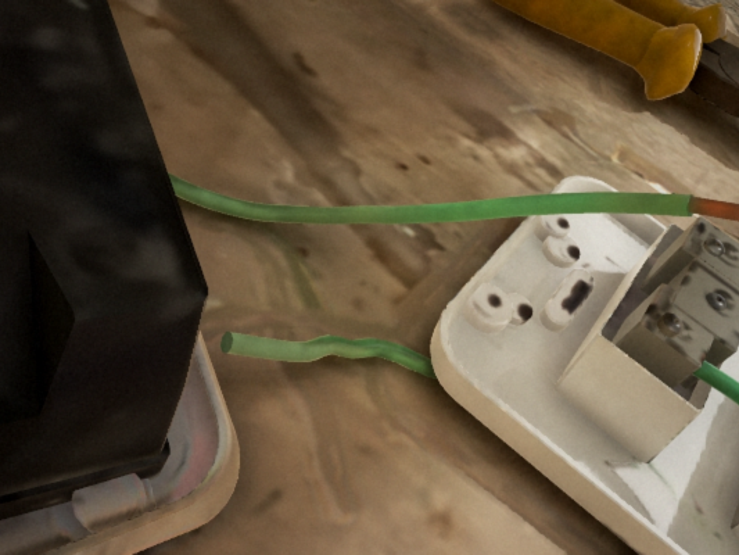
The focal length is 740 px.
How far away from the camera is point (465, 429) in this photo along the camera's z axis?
0.153 m

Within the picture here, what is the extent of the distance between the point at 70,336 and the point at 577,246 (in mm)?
129

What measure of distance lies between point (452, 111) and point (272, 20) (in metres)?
0.059

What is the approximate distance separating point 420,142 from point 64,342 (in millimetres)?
134

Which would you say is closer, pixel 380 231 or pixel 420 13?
pixel 380 231

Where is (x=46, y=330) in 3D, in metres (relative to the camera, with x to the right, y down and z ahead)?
(-0.039, 0.006, 0.090)

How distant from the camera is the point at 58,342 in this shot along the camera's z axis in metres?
0.088

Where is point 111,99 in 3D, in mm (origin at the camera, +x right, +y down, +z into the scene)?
(-37, -25, 106)

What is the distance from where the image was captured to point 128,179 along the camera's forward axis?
0.323 ft

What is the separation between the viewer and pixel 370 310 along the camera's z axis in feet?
0.540

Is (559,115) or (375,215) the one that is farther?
(559,115)

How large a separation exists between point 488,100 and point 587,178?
0.044 meters

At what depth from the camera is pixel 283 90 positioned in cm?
20.0

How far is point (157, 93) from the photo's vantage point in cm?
18.6

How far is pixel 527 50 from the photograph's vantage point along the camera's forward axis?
0.246 metres

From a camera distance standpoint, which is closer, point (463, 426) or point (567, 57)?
point (463, 426)

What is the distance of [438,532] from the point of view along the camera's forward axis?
138mm
